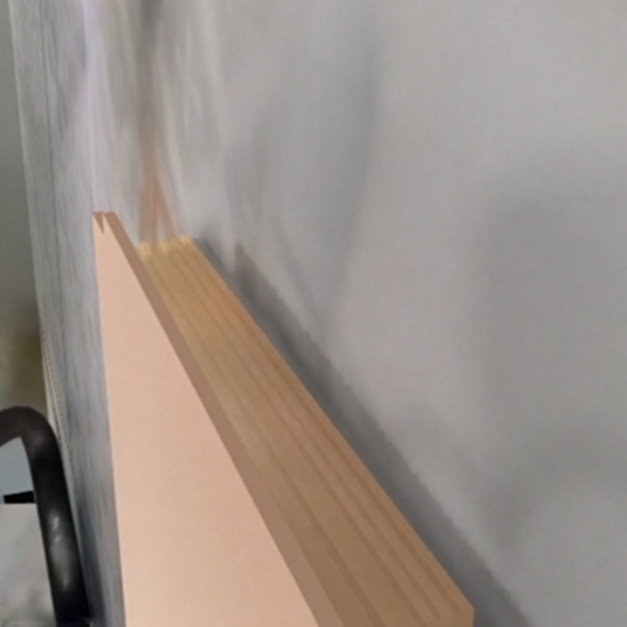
The spot at pixel x=21, y=508 lies at roughly 0.80 metres from the camera.
The z-distance from the camera to the spot at pixel x=148, y=340 is 0.16 metres.
Judging by eye, the spot at pixel x=205, y=439 is 0.13 metres from the camera.
From the viewpoint of this photo, the spot at pixel x=365, y=559 is 0.13 metres away.
The z-distance from the camera to the spot at pixel x=310, y=525 is 0.13 metres.
From where the picture was taken, the spot at pixel x=234, y=537 is about 0.12 metres away.
The distance from the spot at pixel x=205, y=439 to the spot at pixel x=286, y=577 is 0.03 metres.
The vector from the spot at pixel x=21, y=508 to the spot at pixel x=148, y=340 has a length of 0.69 metres.
